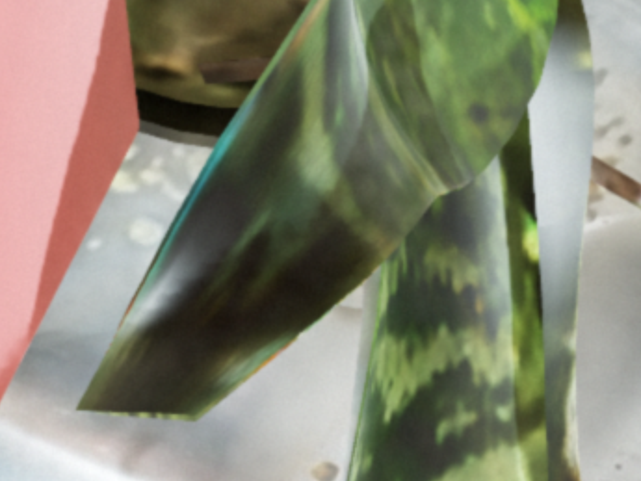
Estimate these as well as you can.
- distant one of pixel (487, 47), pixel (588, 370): Pixel (588, 370)
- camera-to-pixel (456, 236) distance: 19.9 cm
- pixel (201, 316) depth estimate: 7.4 cm
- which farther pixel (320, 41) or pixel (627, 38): Pixel (627, 38)
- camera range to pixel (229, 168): 7.6 cm
